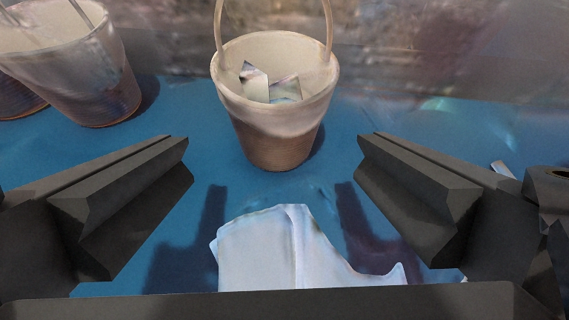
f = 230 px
Question: how far from the spot at (116, 32) are the gripper tips right now
(Unit: mm) Tell me briefly.
Answer: approx 149 mm

Question: By how much should the gripper move forward to bring its tips level with the spot at (290, 45) (mm)? Tell me briefly.
Answer: Still 53 mm.

Question: Where along the depth axis is the spot at (281, 132), counting from the camera (mm)? Tell me briefly.
Answer: Close to 121 mm.

Question: L/R offset to the spot at (290, 45) from the tips (mm)? Tell me briefly.
Answer: About 11 mm to the right, I think.

Question: which direction should the robot hand go, and how much, to face the spot at (281, 132) straight on
(Unit: mm) Answer in a sentence.
Answer: It needs 4 mm to the right and 7 mm up.

Question: Along the gripper frame's vertical axis, how far is the spot at (290, 45) from where the gripper points (mm)? Answer in a sentence.
Answer: You need 55 mm up.

